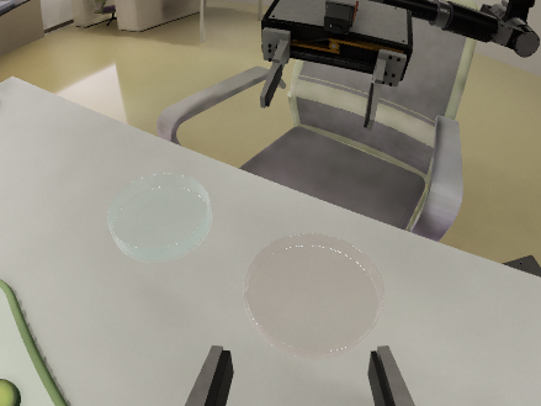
In camera terms, does the TCP go up or down to point at point (374, 4)?
A. up B. down
A
Robot self-check: advance 5 in in gripper direction; still short of the clear petri dish located at (159, 217)?
A. No B. Yes
B
What's the distance from my viewpoint to the clear round shallow dish located at (306, 310)?
A. 9 in B. 4 in
A
Estimate the distance from the camera to point (374, 4).
A. 9 in B. 13 in
B
Find the left/right offset of the clear petri dish located at (159, 217) relative to the tips of the gripper.
A. 5 in right B. 5 in left
B
